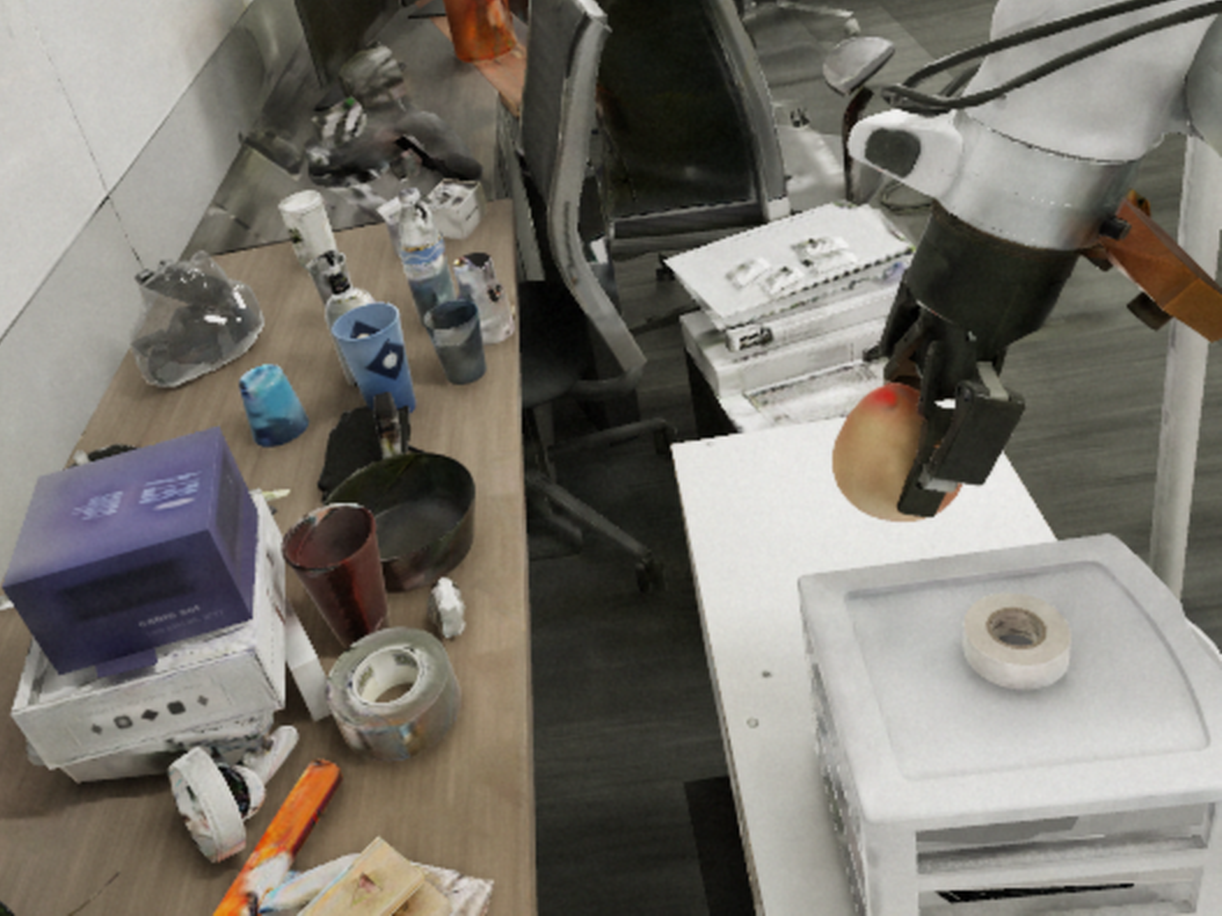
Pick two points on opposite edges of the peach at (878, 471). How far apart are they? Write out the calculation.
True size ≈ 7.6 cm
Endpoints: (874, 389), (881, 519)
Apparent size = √((881 − 874)² + (519 − 389)²) = 130 px
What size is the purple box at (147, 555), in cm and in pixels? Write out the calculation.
True size ≈ 22.1 cm
Endpoints: (7, 596), (257, 524)
Apparent size = √((257 − 7)² + (596 − 524)²) = 260 px
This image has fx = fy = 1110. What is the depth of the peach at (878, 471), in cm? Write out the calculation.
Distance from the camera = focal length × true size / apparent size = 1110 × 7.6 / 130 = 64.9 cm
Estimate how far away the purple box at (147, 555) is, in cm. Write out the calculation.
Distance from the camera = focal length × true size / apparent size = 1110 × 22.1 / 260 = 94.3 cm
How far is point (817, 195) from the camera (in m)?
2.274
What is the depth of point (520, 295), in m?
2.238
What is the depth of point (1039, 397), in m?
2.339
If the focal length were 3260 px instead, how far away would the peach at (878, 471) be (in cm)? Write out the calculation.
Distance from the camera = focal length × true size / apparent size = 3260 × 7.6 / 130 = 190.6 cm
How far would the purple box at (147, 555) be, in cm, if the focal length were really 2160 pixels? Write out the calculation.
Distance from the camera = focal length × true size / apparent size = 2160 × 22.1 / 260 = 183.6 cm
